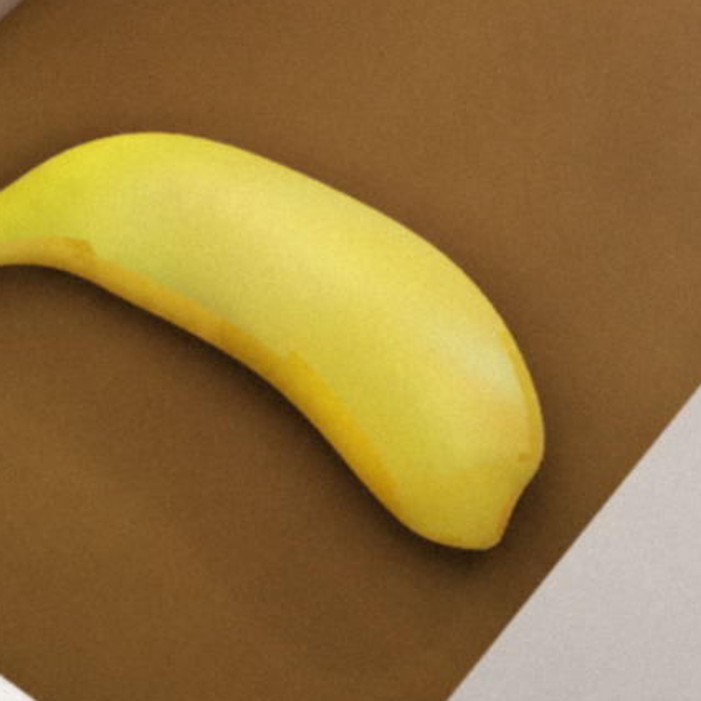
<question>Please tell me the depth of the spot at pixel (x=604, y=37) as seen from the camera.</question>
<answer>~0.344m.</answer>
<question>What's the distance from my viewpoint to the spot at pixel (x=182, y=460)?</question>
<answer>~0.297m.</answer>
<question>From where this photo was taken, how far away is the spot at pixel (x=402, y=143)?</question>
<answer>~0.331m.</answer>
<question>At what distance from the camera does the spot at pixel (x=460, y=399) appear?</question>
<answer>~0.272m.</answer>
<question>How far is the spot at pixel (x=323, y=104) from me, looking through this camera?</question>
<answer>~0.335m.</answer>
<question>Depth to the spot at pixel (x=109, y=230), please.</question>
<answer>~0.295m.</answer>
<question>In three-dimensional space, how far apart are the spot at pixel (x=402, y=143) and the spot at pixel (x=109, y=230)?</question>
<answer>~0.059m.</answer>
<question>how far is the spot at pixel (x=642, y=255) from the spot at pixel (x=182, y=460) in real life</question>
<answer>~0.081m.</answer>
